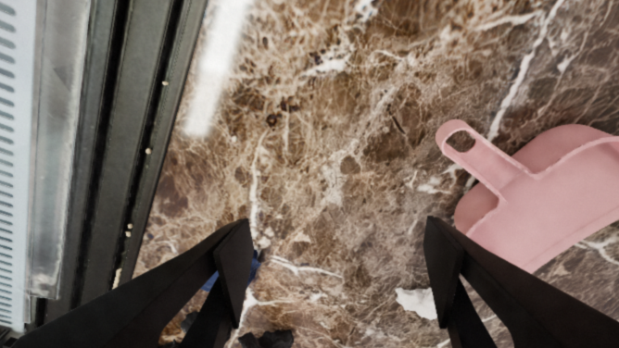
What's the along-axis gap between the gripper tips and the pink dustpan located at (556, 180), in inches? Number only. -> 3.8
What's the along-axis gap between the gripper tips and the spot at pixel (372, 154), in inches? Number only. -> 3.9
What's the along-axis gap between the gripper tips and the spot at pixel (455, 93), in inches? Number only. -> 3.8
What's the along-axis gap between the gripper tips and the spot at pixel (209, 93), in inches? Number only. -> 3.8
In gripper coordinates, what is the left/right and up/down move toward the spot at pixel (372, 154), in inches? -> right by 1.0, down by 0.7
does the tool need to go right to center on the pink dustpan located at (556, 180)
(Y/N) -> Y
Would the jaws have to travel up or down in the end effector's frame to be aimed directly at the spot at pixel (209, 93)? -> up
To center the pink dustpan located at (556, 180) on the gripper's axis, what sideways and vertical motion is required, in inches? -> right by 6.7, down by 1.6
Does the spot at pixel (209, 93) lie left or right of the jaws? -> left
